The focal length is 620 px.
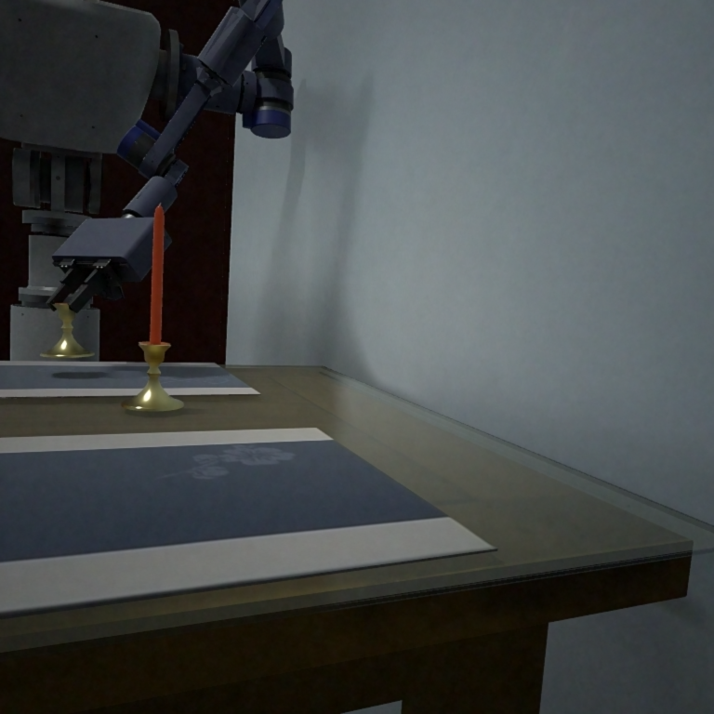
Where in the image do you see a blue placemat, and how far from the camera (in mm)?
(218,529), 353 mm

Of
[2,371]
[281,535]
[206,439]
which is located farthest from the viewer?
[2,371]

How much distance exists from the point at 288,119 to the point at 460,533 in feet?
3.621

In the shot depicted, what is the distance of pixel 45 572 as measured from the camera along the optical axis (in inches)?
11.43

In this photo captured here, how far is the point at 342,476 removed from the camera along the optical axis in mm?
469

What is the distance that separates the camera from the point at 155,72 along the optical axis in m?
1.151

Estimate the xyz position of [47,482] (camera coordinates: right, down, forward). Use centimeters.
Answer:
(-20.6, 8.3, 41.4)

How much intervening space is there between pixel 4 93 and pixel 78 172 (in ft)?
0.596

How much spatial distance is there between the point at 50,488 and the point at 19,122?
0.924 m

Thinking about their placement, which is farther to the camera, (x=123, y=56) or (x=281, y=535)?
(x=123, y=56)

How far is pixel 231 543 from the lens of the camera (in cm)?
33.5

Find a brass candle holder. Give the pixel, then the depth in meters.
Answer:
[71,351], 0.822 meters

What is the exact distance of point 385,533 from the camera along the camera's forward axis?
36.3cm

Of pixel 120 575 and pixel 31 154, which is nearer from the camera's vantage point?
pixel 120 575

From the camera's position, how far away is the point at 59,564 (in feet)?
0.979

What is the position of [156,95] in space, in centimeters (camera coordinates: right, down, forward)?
(-38.4, -50.1, 118.7)

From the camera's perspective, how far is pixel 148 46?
1105 mm

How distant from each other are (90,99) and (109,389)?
0.621 m

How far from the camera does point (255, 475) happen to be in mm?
457

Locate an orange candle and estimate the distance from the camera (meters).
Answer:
(159,264), 0.673 meters
